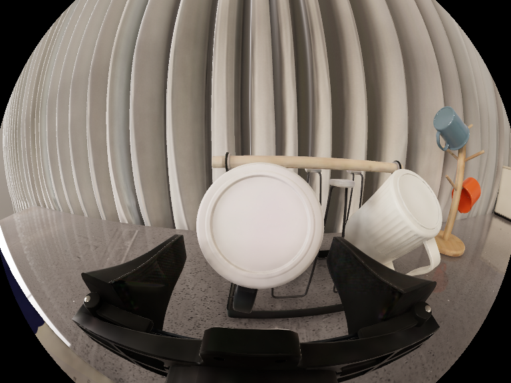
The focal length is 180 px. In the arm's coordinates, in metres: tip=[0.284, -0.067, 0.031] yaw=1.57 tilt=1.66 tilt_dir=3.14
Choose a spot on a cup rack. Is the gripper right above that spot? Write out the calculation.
Cup rack: at (224, 163)
Where the gripper would land: (256, 280)
Gap right in the image ≈ -0.036 m
Gap up in the image ≈ 0.087 m
Image right, in the arm's axes = (cos(yaw), sin(yaw)) = (cos(1.57), sin(1.57)) = (0.001, 1.000)
Image up, in the arm's axes = (-sin(yaw), cos(yaw)) = (-1.000, 0.001)
Move = gap right × image right + gap up × image up = -0.036 × (0.001, 1.000) + 0.087 × (-1.000, 0.001) = (-0.087, -0.036) m
New position = tip + move = (0.284, -0.067) + (-0.087, -0.036) = (0.197, -0.103) m
Distance to move = √((-0.087)² + (-0.036)²) = 0.094 m
Lined up (within 0.02 m)? 0.094 ≥ 0.02, so no
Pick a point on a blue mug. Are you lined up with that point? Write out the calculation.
Blue mug: at (446, 124)
Where the gripper would land: (256, 280)
Gap right in the image ≈ 0.364 m
Gap up in the image ≈ 0.121 m
Image right, in the arm's axes = (cos(yaw), sin(yaw)) = (cos(1.57), sin(1.57)) = (0.001, 1.000)
Image up, in the arm's axes = (-sin(yaw), cos(yaw)) = (-1.000, 0.001)
Move = gap right × image right + gap up × image up = 0.364 × (0.001, 1.000) + 0.121 × (-1.000, 0.001) = (-0.121, 0.364) m
New position = tip + move = (0.284, -0.067) + (-0.121, 0.364) = (0.163, 0.297) m
Distance to move = √((-0.121)² + 0.364²) = 0.384 m
Lined up (within 0.02 m)? 0.384 ≥ 0.02, so no
